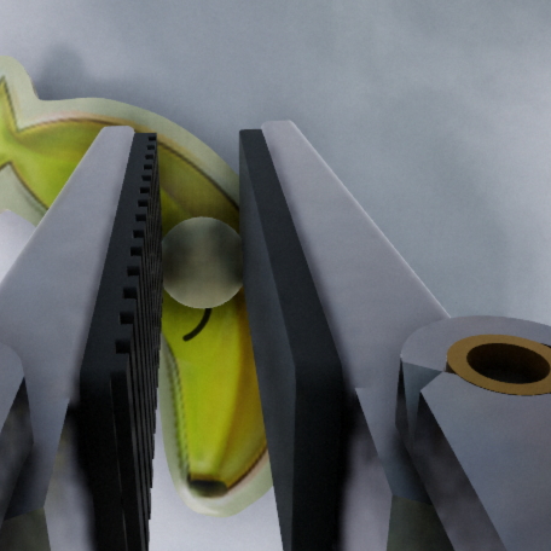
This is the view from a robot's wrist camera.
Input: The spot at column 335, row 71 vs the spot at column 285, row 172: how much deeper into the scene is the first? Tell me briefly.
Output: Roughly 0.065 metres farther from the camera.
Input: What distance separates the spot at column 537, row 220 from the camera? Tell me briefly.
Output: 0.153 metres or so.
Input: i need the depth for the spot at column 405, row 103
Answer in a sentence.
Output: Its depth is about 0.152 metres.
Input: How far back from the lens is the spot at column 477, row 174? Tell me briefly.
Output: Close to 0.153 metres.
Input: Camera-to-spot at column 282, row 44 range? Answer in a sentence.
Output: I'd estimate 0.151 metres.
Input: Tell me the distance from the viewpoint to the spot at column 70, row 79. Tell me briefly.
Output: 0.147 metres, roughly.
